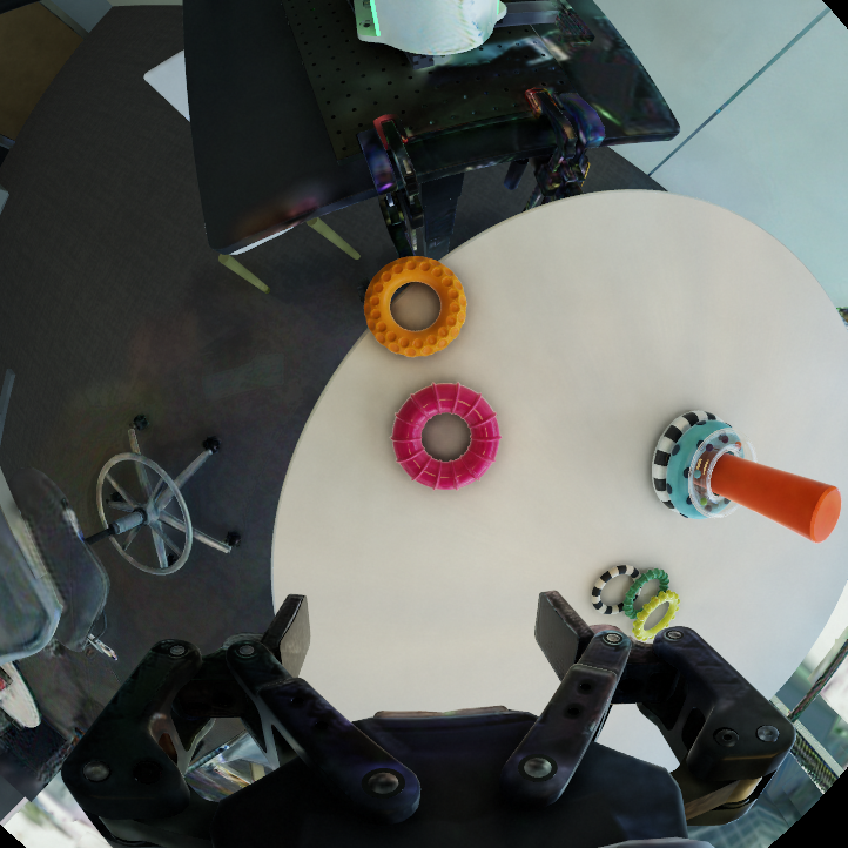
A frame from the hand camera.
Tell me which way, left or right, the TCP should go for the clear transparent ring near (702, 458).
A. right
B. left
A
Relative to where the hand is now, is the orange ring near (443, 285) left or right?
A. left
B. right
B
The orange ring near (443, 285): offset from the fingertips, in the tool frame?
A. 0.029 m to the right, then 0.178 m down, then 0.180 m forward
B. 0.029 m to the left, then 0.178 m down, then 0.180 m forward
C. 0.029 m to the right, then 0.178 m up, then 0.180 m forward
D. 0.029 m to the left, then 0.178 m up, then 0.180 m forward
C
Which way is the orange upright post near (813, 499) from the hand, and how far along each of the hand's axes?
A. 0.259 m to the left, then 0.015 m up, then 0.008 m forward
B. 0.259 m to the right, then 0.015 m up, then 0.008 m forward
B
